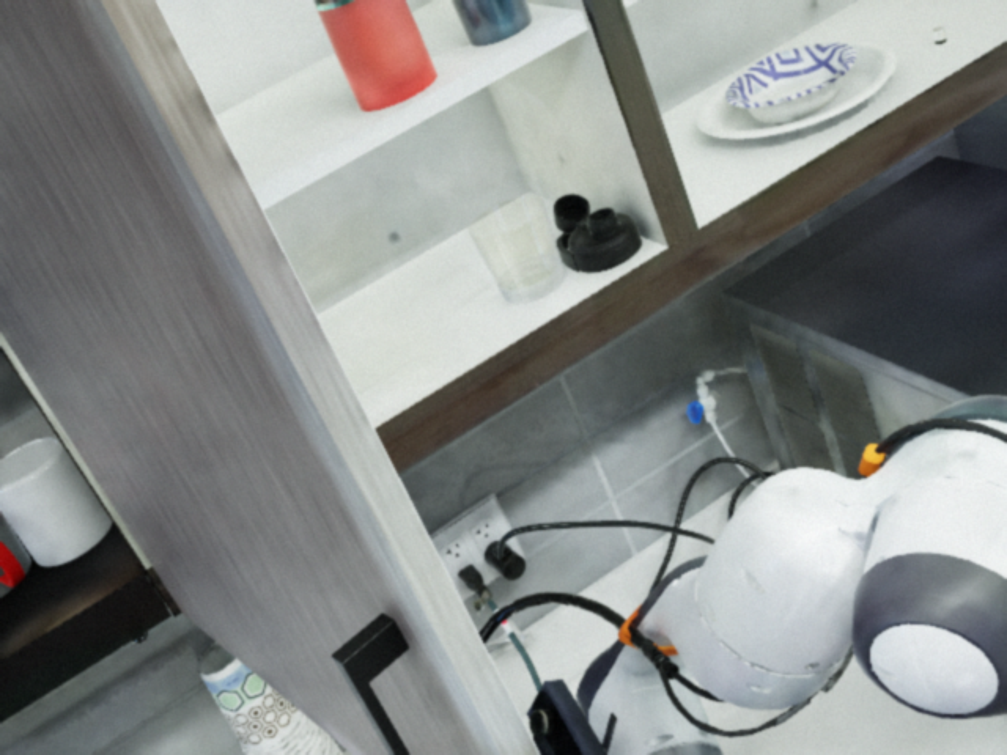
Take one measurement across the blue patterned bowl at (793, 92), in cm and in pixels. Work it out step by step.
True span ≈ 13.4 cm
Edges: (731, 104), (852, 63)
Span in the image = √((852 − 731)² + (104 − 63)²) = 128 px
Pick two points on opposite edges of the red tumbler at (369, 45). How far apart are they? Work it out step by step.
True span ≈ 7.5 cm
Edges: (338, 59), (416, 26)
Span in the image = √((416 − 338)² + (59 − 26)²) = 85 px
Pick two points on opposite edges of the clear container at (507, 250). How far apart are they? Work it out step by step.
True span ≈ 7.4 cm
Edges: (484, 262), (555, 239)
Span in the image = √((555 − 484)² + (262 − 239)²) = 75 px
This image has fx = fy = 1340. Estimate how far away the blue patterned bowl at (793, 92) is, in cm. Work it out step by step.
Depth = focal length × true span ÷ span in the image = 1340 × 13.4 ÷ 128 = 140.3 cm
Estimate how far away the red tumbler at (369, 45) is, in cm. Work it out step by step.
Depth = focal length × true span ÷ span in the image = 1340 × 7.5 ÷ 85 = 118.2 cm
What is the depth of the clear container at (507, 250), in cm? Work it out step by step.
Depth = focal length × true span ÷ span in the image = 1340 × 7.4 ÷ 75 = 132.2 cm
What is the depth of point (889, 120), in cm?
141.0
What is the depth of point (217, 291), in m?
0.570
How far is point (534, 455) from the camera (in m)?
1.737
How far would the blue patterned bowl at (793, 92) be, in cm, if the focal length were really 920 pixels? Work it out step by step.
Depth = focal length × true span ÷ span in the image = 920 × 13.4 ÷ 128 = 96.3 cm
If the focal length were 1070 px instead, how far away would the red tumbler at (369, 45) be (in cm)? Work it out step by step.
Depth = focal length × true span ÷ span in the image = 1070 × 7.5 ÷ 85 = 94.4 cm
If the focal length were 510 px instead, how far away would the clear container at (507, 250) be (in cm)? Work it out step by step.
Depth = focal length × true span ÷ span in the image = 510 × 7.4 ÷ 75 = 50.3 cm
